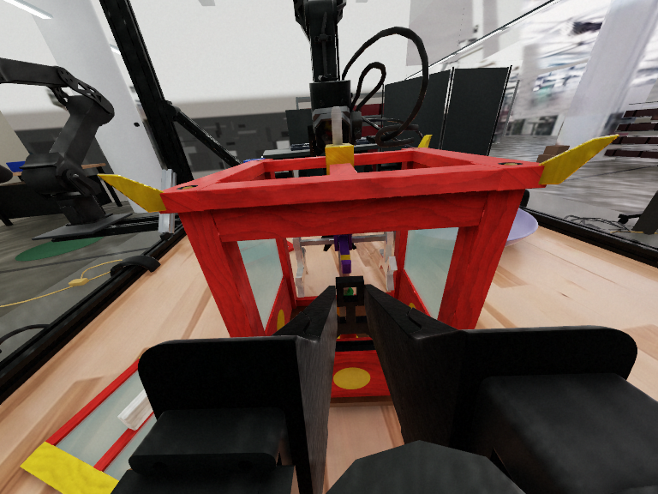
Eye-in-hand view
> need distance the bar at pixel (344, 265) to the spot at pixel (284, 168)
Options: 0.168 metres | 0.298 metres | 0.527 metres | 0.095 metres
0.095 metres
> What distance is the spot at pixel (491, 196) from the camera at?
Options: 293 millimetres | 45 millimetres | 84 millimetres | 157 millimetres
84 millimetres
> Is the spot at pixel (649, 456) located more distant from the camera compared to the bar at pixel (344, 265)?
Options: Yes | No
No
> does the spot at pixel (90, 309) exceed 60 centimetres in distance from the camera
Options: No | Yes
No
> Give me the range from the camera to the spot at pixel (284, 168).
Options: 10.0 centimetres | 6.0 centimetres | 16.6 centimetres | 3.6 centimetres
16.6 centimetres
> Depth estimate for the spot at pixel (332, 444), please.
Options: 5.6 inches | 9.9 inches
5.6 inches
